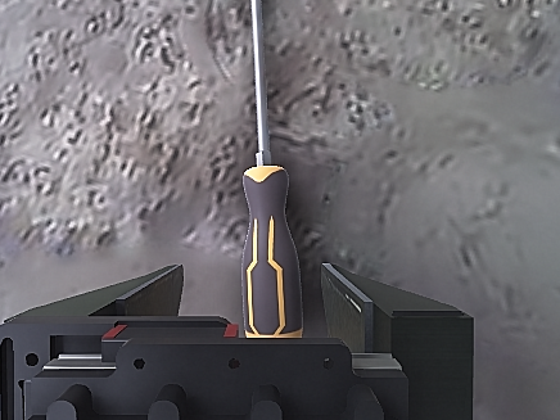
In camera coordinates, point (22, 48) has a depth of 19.9cm.
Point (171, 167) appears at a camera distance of 18.9cm.
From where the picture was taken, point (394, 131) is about 18.6cm away.
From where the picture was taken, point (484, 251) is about 17.9cm away.
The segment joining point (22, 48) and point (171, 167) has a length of 13.2cm.
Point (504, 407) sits 17.3cm from the camera.
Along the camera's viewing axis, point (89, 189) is 19.0cm out.
